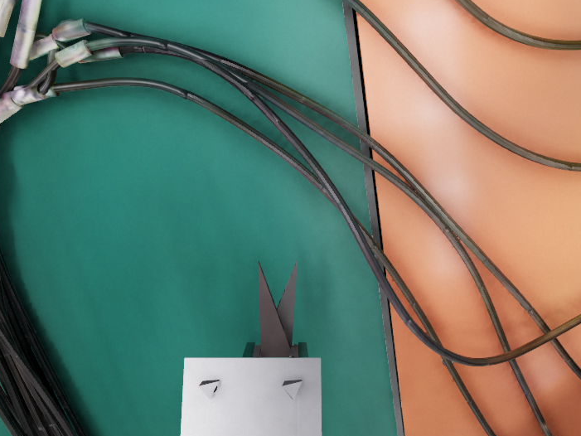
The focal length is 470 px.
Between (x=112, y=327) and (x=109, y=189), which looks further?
(x=112, y=327)

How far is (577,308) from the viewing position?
9.50 inches

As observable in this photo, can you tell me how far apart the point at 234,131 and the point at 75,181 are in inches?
3.33

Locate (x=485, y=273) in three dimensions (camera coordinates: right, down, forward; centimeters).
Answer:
(9.8, 2.8, 23.5)

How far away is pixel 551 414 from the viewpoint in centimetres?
26.7

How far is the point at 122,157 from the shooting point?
0.23 meters

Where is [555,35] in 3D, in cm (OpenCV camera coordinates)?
(11.0, -7.6, 19.5)

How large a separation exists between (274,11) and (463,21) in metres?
0.08

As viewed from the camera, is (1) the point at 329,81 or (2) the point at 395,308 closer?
(2) the point at 395,308

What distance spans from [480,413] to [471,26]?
203 millimetres

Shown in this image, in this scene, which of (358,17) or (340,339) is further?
(340,339)

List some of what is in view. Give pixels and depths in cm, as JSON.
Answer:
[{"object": "black cable", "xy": [502, 336], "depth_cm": 24.1}]

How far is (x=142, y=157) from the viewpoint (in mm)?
232

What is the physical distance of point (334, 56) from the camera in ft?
0.71

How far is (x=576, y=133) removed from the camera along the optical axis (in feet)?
0.69

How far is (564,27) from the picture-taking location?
19.4 cm

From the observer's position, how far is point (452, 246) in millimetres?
230

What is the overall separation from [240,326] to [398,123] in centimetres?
14.1
